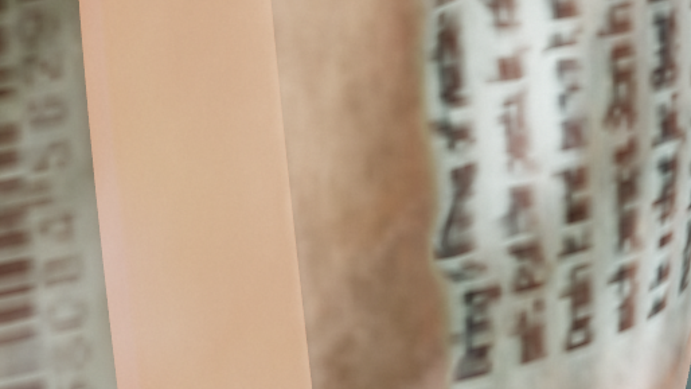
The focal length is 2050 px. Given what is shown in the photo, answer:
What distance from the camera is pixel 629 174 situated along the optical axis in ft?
0.338

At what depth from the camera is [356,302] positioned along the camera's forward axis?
97 mm

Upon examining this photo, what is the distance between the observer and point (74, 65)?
0.294 ft

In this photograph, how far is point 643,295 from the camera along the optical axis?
105 mm

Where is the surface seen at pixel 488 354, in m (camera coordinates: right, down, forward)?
(0.007, 0.008, 0.101)

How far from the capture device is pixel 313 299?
0.316 ft

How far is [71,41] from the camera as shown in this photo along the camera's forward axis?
0.294 ft

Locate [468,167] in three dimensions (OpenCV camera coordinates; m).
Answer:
(0.006, -0.001, 0.099)

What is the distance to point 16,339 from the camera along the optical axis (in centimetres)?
9.0

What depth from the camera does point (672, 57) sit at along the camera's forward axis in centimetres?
10.3

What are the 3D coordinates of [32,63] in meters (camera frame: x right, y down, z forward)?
(-0.014, -0.006, 0.089)

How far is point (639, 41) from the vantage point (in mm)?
102
